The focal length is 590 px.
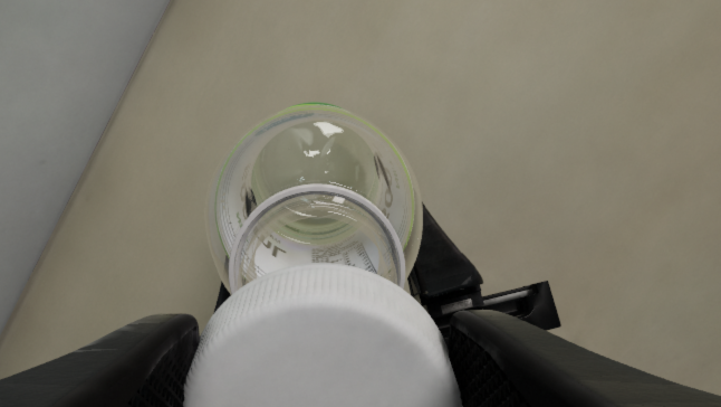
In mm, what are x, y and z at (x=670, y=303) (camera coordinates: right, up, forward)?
(157, -51, 313)

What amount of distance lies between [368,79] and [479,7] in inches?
3.07

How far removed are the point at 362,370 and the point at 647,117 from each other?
0.936 feet

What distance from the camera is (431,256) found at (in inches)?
9.15

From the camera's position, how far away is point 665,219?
312mm

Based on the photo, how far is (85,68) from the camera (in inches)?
16.73

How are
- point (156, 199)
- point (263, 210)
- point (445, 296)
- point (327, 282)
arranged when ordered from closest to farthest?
point (327, 282)
point (263, 210)
point (445, 296)
point (156, 199)

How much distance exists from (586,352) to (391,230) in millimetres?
74

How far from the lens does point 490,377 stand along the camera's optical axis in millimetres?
71

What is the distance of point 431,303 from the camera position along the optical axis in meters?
0.241

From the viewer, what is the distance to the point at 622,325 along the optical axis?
32.3 cm

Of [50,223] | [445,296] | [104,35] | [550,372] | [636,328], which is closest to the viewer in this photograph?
[550,372]

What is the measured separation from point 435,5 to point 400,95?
56 millimetres

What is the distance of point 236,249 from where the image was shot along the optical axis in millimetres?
133

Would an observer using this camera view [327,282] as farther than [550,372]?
Yes

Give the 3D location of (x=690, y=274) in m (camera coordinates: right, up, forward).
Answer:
(0.164, -0.036, 0.309)

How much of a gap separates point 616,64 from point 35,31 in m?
0.352

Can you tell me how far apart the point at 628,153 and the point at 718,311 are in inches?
3.46

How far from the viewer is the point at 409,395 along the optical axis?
78 millimetres

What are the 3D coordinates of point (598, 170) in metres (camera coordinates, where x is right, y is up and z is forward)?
(0.125, 0.017, 0.324)

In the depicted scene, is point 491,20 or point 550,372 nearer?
point 550,372

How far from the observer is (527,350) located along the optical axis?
0.065 metres

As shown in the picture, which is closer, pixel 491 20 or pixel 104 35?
pixel 491 20
